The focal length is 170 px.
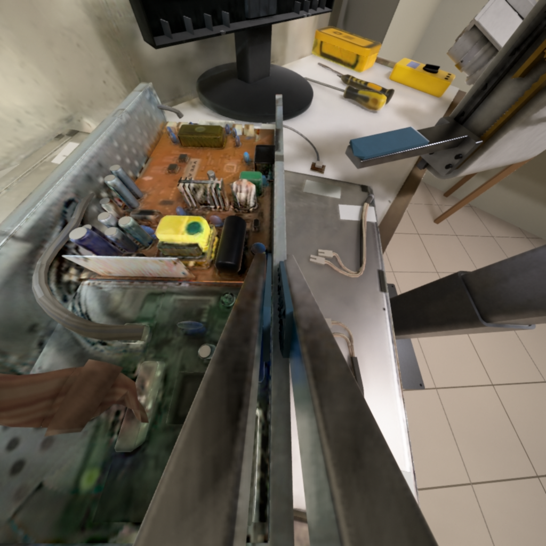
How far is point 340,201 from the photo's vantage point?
0.598 ft

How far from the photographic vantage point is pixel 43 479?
69 mm

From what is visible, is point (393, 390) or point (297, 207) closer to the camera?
point (393, 390)

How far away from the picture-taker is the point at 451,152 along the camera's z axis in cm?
13.6

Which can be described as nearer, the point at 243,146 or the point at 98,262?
the point at 98,262

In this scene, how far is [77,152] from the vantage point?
4.31 inches

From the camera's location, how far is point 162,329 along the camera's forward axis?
0.312 feet

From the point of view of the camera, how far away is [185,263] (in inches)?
4.23

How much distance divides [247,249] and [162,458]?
112 millimetres

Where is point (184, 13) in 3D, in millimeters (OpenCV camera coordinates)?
(-91, -268, 171)

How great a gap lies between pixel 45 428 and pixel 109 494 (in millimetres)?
43

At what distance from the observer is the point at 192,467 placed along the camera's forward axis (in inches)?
0.68

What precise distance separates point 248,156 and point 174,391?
18.7 cm

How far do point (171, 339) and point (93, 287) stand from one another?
0.066 meters

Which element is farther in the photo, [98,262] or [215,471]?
[98,262]

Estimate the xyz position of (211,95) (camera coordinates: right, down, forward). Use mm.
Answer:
(-96, -280, 260)

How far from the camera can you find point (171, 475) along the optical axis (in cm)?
1.7
